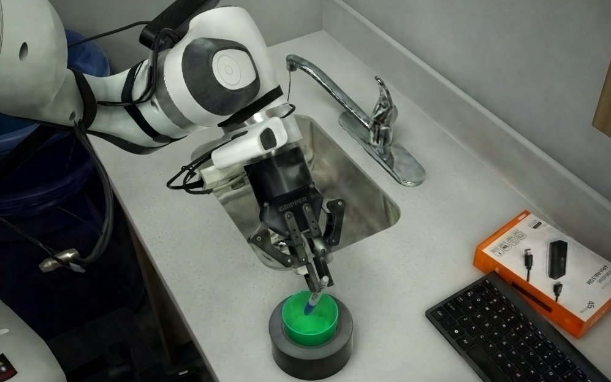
> Is the black keyboard at (x=463, y=318) located more distant from the camera compared to the faucet at (x=403, y=162)?
No
> Is the spot at pixel (x=550, y=206) located more distant from the camera compared to the spot at pixel (x=86, y=220)?
No
> Is the spot at pixel (x=165, y=316) located more distant from the camera compared to the spot at pixel (x=303, y=100)?
Yes
> Is the spot at pixel (x=498, y=19) located more distant from the camera compared to the spot at pixel (x=33, y=75)?
Yes
> Report the depth value at the spot at pixel (x=68, y=3). A rough figure will do.
6ft or so.
